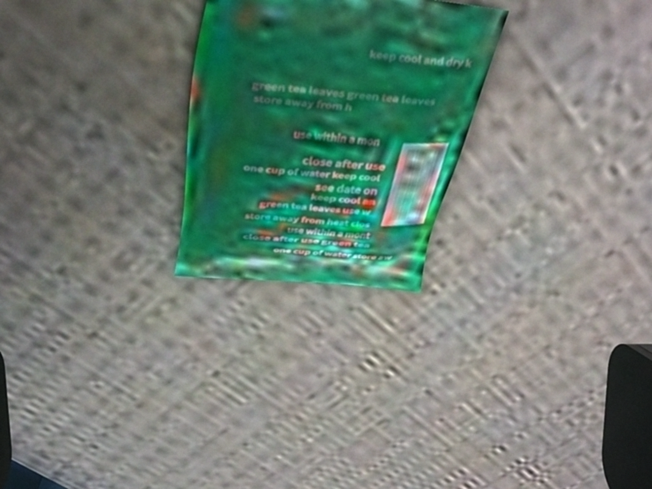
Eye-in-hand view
Looking down the gripper's axis, the fingertips are behind the green packet by 8 cm.
From the wrist cam's viewpoint, getting the tool on the green packet means going up.
The off-center distance of the spot at pixel column 140, row 28 from the gripper centerline is 5 cm left.
Right now, the spot at pixel column 451, row 301 is 14 cm from the gripper tips.
Measured sideways from the fingers, the position of the spot at pixel column 478, row 351 is 6 cm right.
In this image, the depth of the spot at pixel column 140, row 28 is roughly 16 cm.
